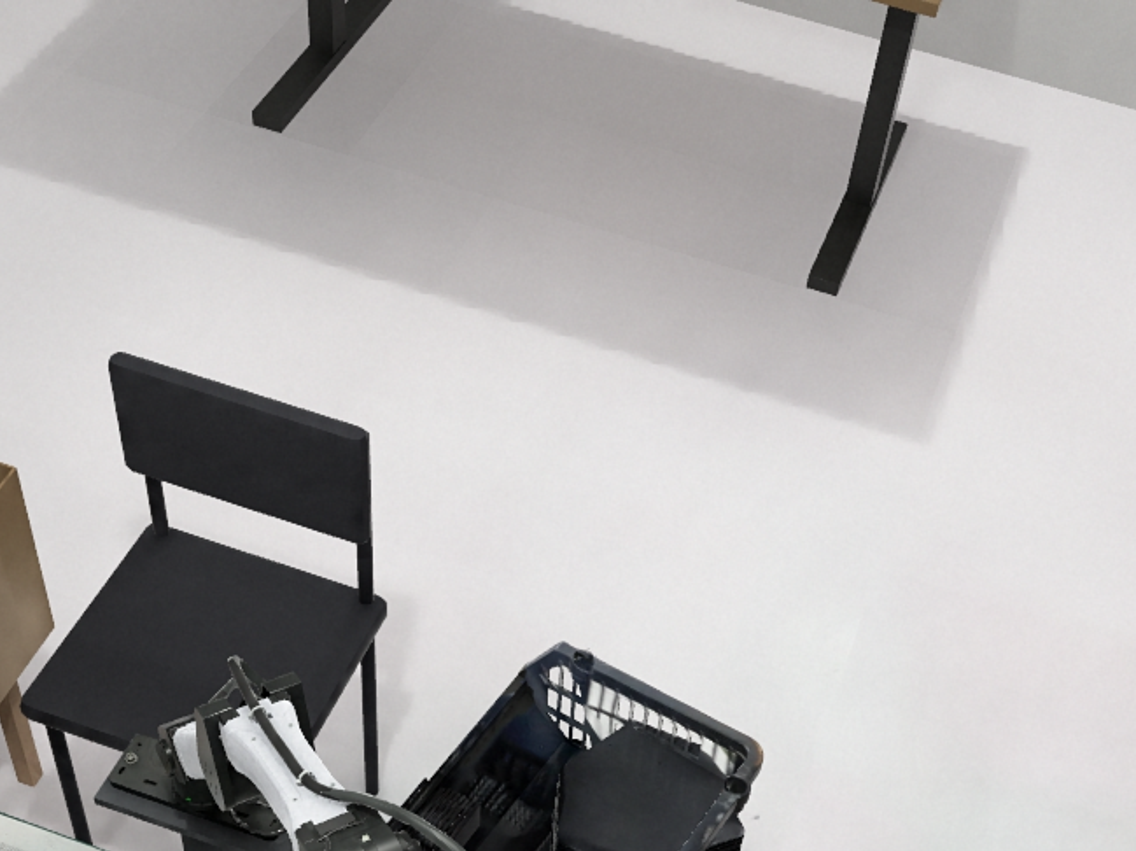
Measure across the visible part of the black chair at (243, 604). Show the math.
Real size ≈ 40.4 cm
Edge pixels: (94, 598), (386, 610)
Size in pixels = √((386 - 94)² + (610 - 598)²) = 292 px
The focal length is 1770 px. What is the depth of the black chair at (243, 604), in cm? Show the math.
Distance = focal length · real size / size in pixels = 1770 · 40.4 / 292 = 244.9 cm
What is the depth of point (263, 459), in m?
2.309
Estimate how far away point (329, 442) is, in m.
2.241
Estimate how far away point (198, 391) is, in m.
2.257
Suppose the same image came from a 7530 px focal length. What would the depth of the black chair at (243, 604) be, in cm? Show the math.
Distance = focal length · real size / size in pixels = 7530 · 40.4 / 292 = 1041.8 cm
